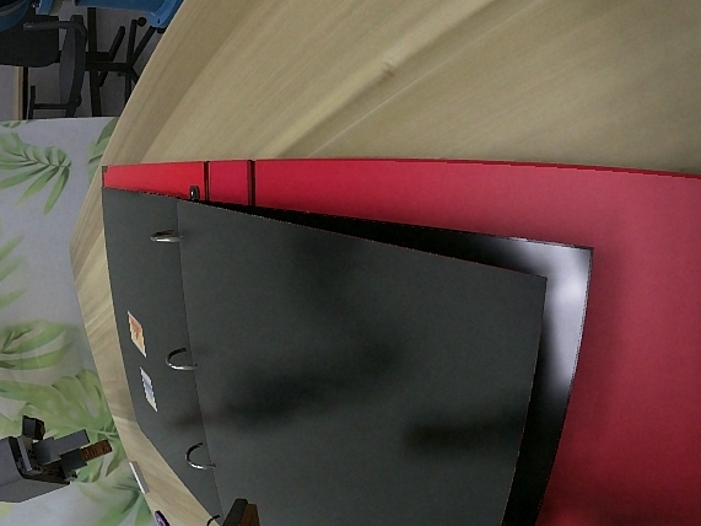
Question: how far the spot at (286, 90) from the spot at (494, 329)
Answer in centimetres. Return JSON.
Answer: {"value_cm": 14.5}

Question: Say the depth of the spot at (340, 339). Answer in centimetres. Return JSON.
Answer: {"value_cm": 13.1}

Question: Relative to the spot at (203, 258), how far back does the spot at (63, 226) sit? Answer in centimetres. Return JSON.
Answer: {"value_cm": 49.5}

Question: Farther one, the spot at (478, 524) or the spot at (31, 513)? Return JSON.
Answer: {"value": "spot at (31, 513)"}

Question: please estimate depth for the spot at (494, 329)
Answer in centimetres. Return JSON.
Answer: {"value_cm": 8.8}

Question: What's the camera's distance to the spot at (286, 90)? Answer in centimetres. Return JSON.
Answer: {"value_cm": 18.3}

